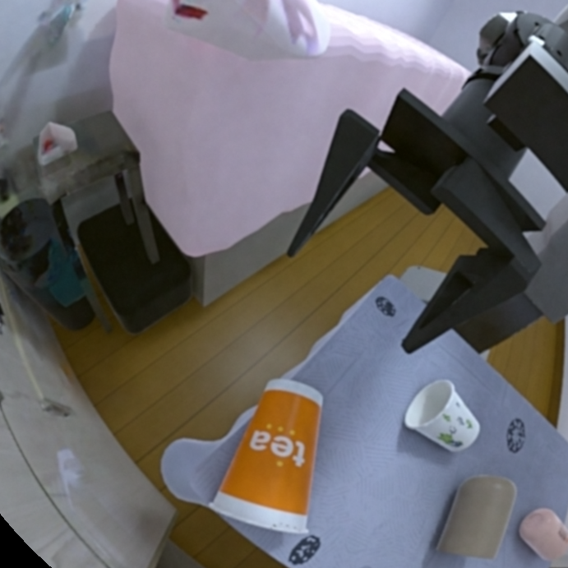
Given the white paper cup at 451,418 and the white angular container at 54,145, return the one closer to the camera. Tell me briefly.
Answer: The white paper cup is closer.
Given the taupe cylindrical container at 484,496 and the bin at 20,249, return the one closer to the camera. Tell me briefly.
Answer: The taupe cylindrical container is closer.
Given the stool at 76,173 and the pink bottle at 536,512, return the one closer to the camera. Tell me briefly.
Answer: The pink bottle is closer.
